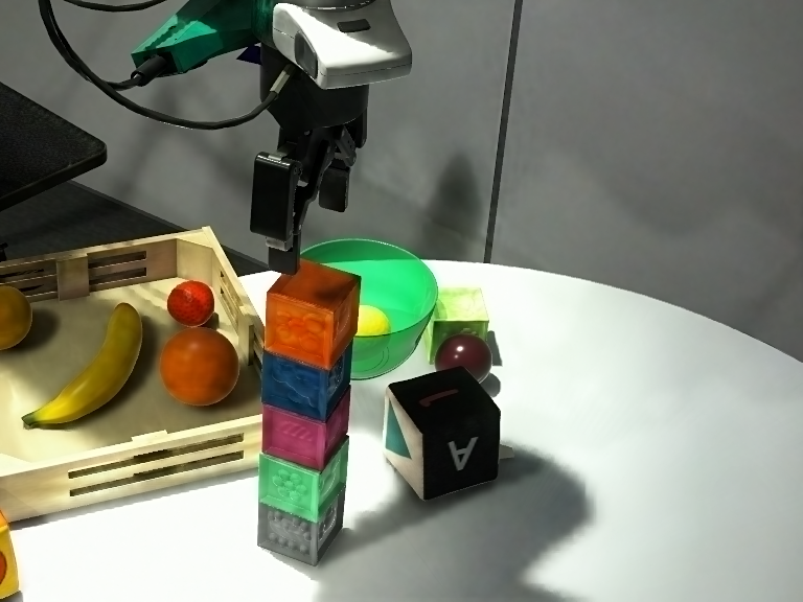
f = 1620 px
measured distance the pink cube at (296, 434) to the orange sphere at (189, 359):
0.2m.
